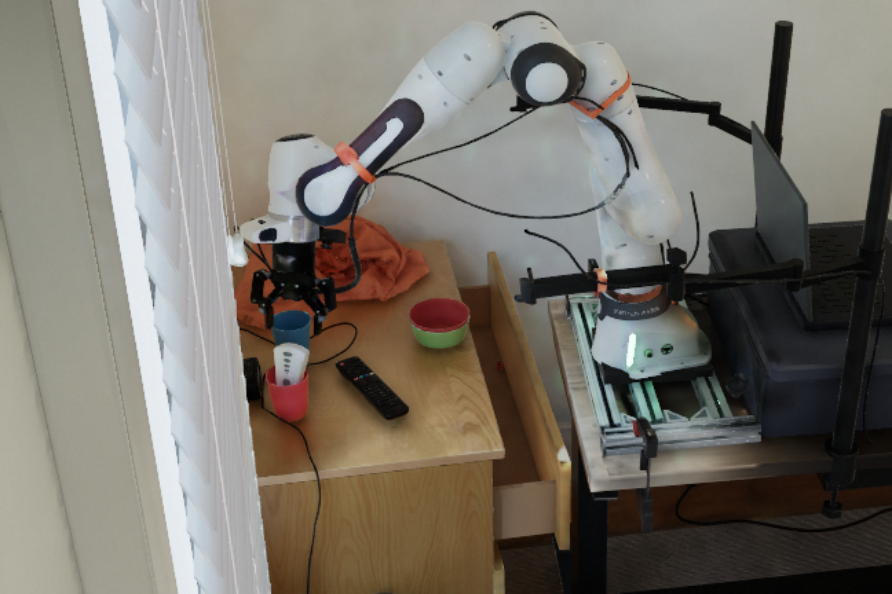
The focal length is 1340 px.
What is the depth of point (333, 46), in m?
2.814
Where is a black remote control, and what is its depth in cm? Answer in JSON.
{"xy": [362, 384], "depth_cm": 246.4}
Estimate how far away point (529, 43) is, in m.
2.147
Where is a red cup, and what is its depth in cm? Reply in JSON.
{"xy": [285, 407], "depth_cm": 237.9}
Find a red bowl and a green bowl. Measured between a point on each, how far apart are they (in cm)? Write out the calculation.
Red bowl: pixel (426, 311), depth ≈ 267.5 cm
Green bowl: pixel (434, 340), depth ≈ 259.2 cm
Gap across the image ≈ 5.9 cm
Depth gap = 267.5 − 259.2 = 8.3 cm
Total distance = √(gap across the image² + depth gap²) = √(5.9² + 8.3²) = 10.2 cm
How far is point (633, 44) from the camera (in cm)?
293.4
